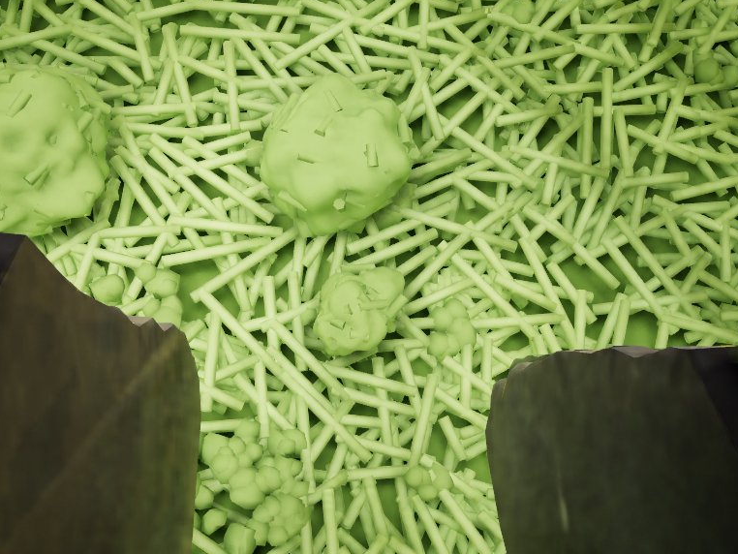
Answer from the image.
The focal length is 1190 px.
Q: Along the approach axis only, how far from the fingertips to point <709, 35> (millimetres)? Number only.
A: 85
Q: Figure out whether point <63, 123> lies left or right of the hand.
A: left
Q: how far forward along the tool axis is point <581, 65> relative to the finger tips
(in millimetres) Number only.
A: 82
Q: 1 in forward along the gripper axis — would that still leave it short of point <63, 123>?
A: Yep.
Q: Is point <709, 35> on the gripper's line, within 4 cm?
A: Nope.
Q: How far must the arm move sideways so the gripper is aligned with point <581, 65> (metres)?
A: right: 0.038
